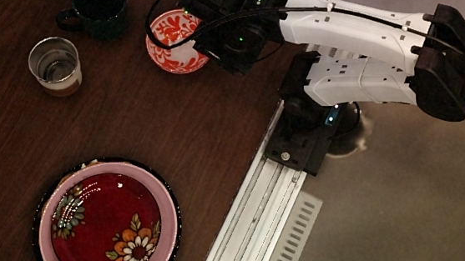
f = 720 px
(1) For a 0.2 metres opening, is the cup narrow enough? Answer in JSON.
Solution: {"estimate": true}
